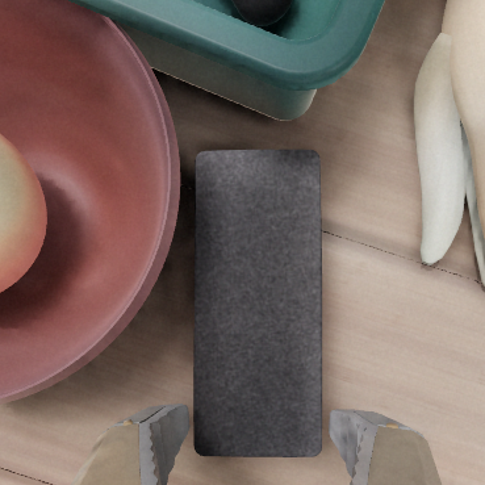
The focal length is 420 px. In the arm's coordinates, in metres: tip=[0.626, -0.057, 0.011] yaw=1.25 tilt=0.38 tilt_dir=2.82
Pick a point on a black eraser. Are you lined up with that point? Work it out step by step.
Black eraser: pixel (238, 260)
Going straight down, the gripper lands at: (256, 412)
Error right in the picture ≈ -0.007 m
Error up in the picture ≈ 0.059 m
Picture right, in the arm's axes = (cos(yaw), sin(yaw)) = (cos(1.25), sin(1.25)) = (0.315, 0.949)
Picture up, in the arm's axes = (-sin(yaw), cos(yaw)) = (-0.949, 0.315)
Move = error right × picture right + error up × picture up = -0.007 × (0.315, 0.949) + 0.059 × (-0.949, 0.315) = (-0.058, 0.012) m
Goal = tip + move = (0.626, -0.057) + (-0.058, 0.012) = (0.568, -0.045) m
Distance to move = √((-0.058)² + 0.012²) = 0.059 m
Lined up (within 0.02 m)? 0.059 ≥ 0.02, so no
